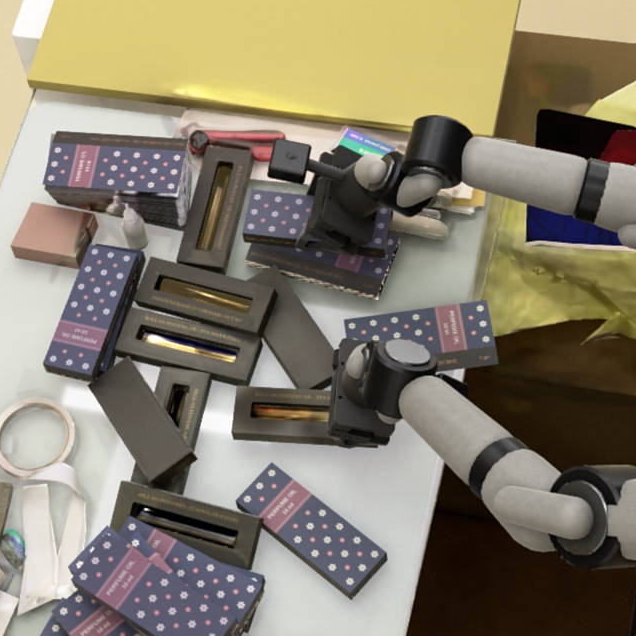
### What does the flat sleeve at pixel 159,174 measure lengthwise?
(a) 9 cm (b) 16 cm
b

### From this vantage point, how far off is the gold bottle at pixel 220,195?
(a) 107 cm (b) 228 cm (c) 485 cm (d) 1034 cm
b

